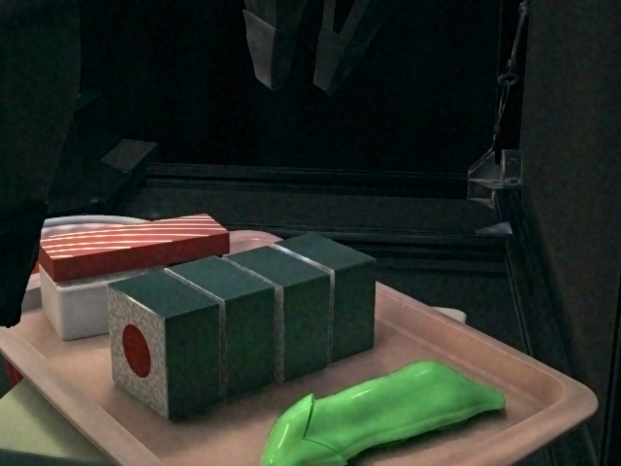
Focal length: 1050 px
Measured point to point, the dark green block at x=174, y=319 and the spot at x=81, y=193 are 21.6 in apart.
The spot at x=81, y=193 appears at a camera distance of 33.8 in.
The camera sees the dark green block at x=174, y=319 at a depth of 13.1 in.
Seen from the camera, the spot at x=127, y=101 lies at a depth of 40.8 in.
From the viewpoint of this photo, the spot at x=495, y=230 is 32.6 in away.
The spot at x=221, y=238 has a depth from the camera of 16.6 in.
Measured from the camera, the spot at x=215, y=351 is 13.7 in away.
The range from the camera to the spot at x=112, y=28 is 39.8 in.
